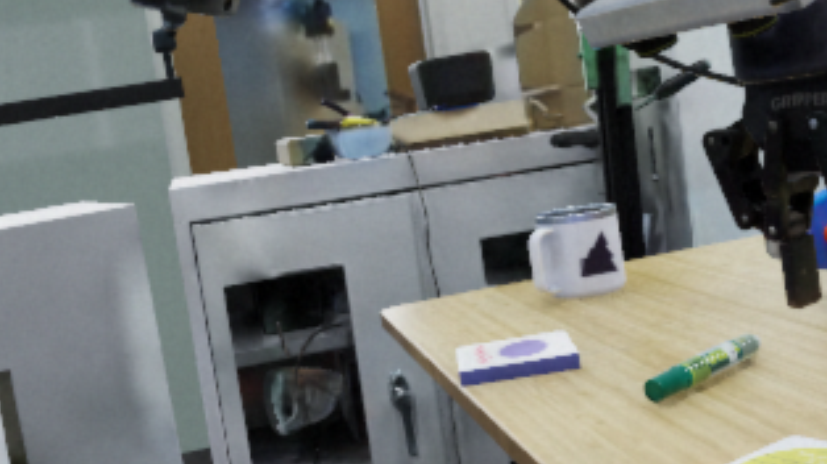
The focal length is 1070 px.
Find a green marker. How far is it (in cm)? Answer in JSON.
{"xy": [733, 349], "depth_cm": 80.7}
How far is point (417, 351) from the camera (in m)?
1.052
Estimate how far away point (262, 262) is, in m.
1.674
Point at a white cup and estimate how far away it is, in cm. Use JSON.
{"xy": [578, 235], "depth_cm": 113.4}
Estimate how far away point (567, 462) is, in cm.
66.8
